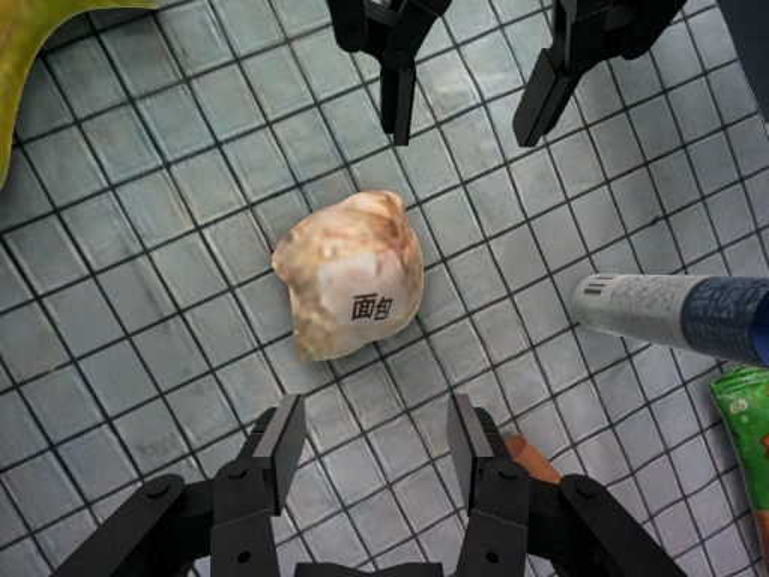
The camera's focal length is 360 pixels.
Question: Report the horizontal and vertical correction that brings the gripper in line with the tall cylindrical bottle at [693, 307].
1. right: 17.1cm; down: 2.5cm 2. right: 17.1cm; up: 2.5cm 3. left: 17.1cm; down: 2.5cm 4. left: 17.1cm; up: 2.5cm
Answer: 2

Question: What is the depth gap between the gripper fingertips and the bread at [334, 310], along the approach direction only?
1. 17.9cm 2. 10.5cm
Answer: 2

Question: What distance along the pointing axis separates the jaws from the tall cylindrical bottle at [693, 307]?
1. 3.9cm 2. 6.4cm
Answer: 2

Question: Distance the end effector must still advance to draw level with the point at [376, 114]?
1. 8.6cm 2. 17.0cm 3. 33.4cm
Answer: 2

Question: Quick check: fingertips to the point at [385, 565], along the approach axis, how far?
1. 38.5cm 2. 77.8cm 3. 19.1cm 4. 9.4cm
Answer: 4

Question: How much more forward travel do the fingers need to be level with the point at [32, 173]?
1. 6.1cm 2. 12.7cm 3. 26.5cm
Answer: 2

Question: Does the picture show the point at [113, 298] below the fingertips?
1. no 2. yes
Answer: 1

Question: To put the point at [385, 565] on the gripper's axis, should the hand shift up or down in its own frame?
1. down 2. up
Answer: 1

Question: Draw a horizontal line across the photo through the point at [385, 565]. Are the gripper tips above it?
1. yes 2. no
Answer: 1

